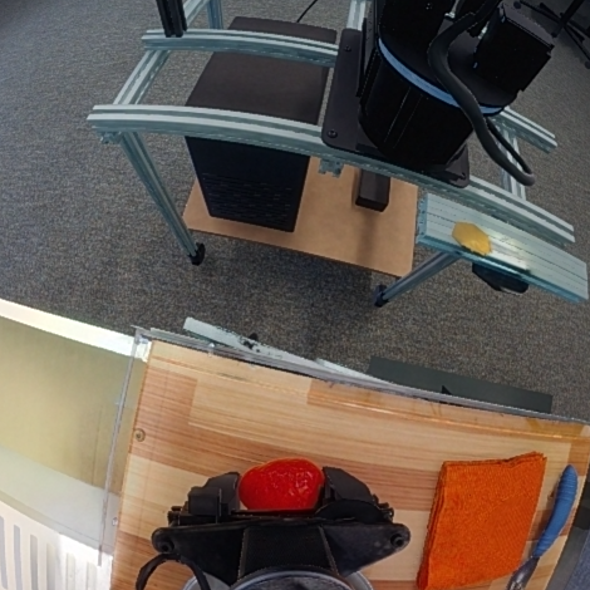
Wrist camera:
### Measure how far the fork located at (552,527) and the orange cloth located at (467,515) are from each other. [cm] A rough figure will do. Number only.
10

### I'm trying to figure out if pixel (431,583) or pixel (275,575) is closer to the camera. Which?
pixel (275,575)

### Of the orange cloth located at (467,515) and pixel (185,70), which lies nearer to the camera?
orange cloth located at (467,515)

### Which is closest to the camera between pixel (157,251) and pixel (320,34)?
pixel (320,34)

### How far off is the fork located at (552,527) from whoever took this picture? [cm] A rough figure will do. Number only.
18

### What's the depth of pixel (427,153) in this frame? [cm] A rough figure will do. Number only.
22

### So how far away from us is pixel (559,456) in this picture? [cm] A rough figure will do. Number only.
21

